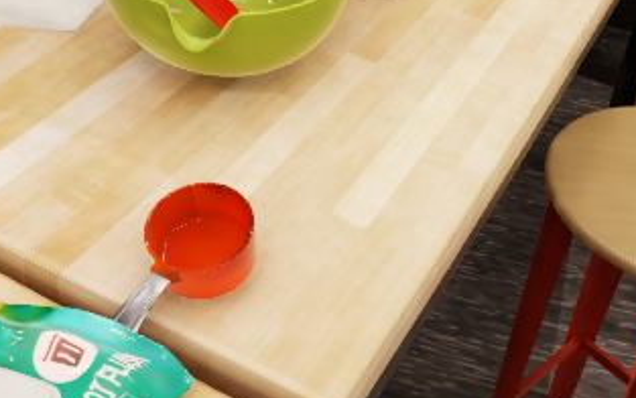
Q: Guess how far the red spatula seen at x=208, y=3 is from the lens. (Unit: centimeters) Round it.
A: 74 centimetres
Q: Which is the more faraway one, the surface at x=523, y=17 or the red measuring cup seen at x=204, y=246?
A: the surface at x=523, y=17
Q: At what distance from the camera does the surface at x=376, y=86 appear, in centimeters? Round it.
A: 73 centimetres
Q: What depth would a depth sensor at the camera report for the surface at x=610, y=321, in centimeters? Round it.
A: 185 centimetres
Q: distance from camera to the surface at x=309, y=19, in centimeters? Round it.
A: 66 centimetres
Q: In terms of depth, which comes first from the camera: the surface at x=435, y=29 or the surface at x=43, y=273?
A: the surface at x=43, y=273
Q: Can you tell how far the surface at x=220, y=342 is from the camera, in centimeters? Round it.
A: 55 centimetres
